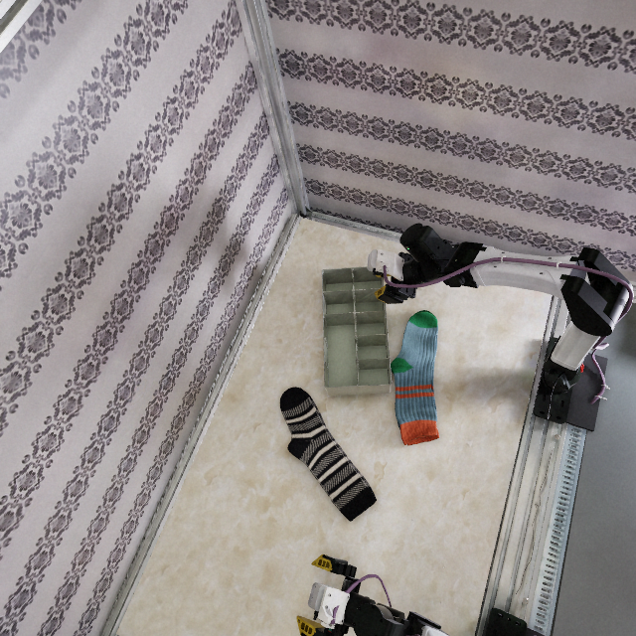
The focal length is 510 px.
Q1. Identify whichever of the surface at (328, 243) and the striped sock at (331, 474) lies farther from the camera. Reply in plain English.
A1. The surface at (328, 243), it's more distant.

Q2. Identify whichever of the surface at (557, 62) and the blue sock at (410, 421) lies farther from the camera. Reply in plain English.
A2. The blue sock at (410, 421), it's more distant.

Q3. Identify whichever of the grey box at (345, 293) and the surface at (578, 182) lies farther from the camera. Reply in plain English.
A3. The grey box at (345, 293), it's more distant.

Q4. Give me the direct distance from the blue sock at (410, 421) to the striped sock at (331, 474). Reply in plain English.
A4. 8.7 inches

Q5. How much distance separates the camera from the surface at (416, 607)? Reply in plain English.
A5. It's about 41.3 inches away.

Q6. Depth reading at the surface at (23, 530)? Reply in plain English.
A6. Its depth is about 30.8 inches.

Q7. For this image, determine the depth of the surface at (455, 221). Reply in plain English.
A7. The depth is 52.0 inches.

